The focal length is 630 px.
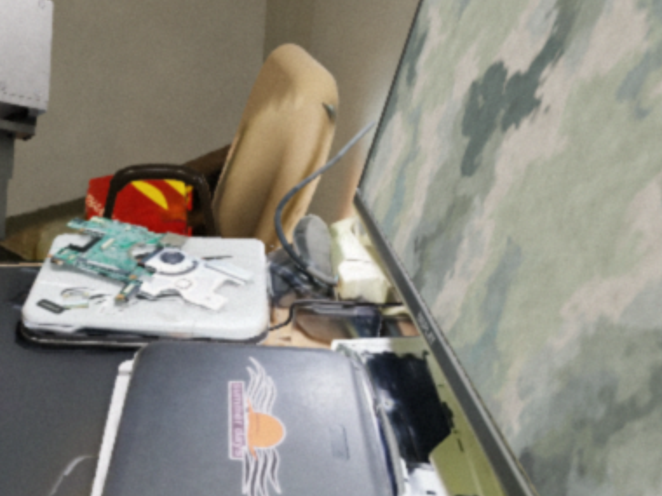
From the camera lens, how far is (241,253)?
0.759 meters

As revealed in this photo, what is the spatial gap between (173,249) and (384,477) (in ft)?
1.234

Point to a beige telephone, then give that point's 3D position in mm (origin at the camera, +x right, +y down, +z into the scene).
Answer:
[364,284], at (25, 39, 656)

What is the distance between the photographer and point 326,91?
0.937 meters

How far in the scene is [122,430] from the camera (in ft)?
1.479

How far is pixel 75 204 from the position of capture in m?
2.188

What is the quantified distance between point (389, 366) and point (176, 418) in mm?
199

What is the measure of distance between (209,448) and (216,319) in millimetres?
200

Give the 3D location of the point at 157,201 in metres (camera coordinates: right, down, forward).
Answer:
(-0.520, -0.142, 1.859)

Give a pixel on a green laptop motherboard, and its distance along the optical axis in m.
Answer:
(112,241), 0.728 m

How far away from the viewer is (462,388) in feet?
1.389

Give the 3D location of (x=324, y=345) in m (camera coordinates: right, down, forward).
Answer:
(-0.011, 0.099, 0.649)

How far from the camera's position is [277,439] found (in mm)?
471

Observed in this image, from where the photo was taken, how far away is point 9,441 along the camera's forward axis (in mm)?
466

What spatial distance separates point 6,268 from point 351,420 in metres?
0.505

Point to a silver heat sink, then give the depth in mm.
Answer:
(169, 272), 677 mm

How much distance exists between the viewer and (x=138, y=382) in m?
0.508
